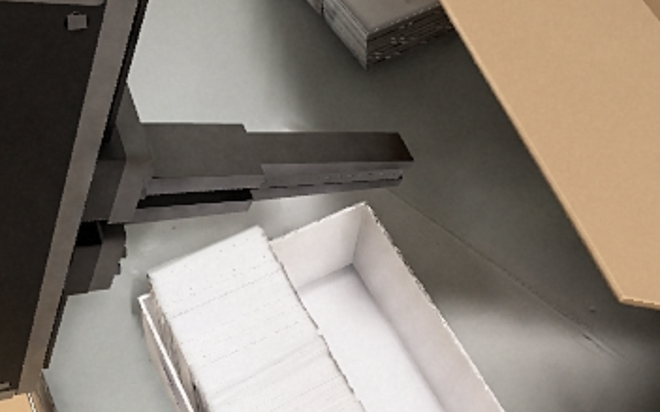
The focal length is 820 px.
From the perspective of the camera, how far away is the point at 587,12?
362 millimetres

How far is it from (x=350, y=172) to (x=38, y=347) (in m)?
0.104

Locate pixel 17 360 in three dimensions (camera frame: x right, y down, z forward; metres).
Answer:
(-0.090, 0.044, 0.237)

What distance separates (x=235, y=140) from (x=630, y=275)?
0.112m

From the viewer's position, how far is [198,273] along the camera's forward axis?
33.5 cm

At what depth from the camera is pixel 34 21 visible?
0.144 metres

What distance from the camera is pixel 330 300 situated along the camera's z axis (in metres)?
0.433

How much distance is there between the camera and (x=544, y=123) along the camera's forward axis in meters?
0.240

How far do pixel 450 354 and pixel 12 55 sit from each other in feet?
0.865

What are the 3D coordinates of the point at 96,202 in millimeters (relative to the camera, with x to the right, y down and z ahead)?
(-56, -1, 196)

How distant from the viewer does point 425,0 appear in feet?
1.707

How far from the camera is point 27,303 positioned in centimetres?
21.5

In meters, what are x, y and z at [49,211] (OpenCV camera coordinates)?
(-0.064, 0.001, 0.188)

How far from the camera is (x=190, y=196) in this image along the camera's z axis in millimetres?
229

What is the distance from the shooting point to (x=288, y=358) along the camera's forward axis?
31.9cm
